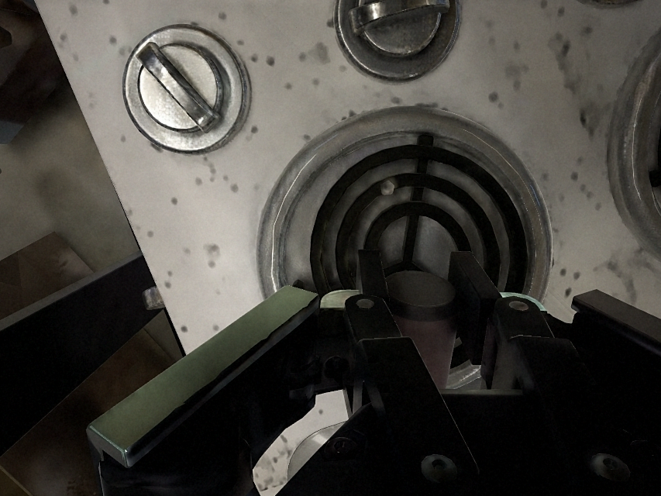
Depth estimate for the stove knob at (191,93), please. Approximately 198 millimeters
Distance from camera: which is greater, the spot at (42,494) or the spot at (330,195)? The spot at (42,494)
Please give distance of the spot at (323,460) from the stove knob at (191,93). Approximately 162 millimeters
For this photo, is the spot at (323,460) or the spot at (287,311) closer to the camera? The spot at (323,460)
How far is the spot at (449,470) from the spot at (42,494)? Approximately 724 millimeters
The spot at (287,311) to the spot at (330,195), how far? Approximately 100 millimeters
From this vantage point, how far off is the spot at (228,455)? Approximately 80 millimeters
